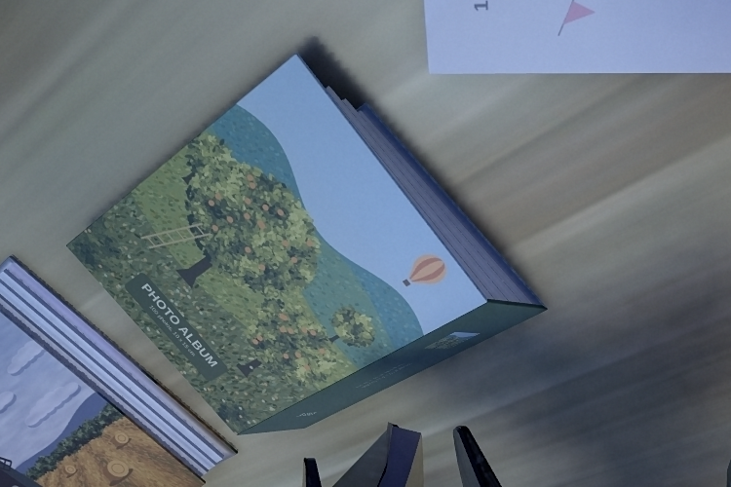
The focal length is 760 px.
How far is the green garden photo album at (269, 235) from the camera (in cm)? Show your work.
Physical size ≈ 15.8 cm
Opposite edges: (189, 143), (398, 381)
Size in the image = √((398 - 189)² + (381 - 143)²) = 317 px
Distance = focal length · physical size / size in the image = 760 · 15.8 / 317 = 37.9 cm
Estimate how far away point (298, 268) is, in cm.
34.9
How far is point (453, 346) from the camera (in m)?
0.378
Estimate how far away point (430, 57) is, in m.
0.270
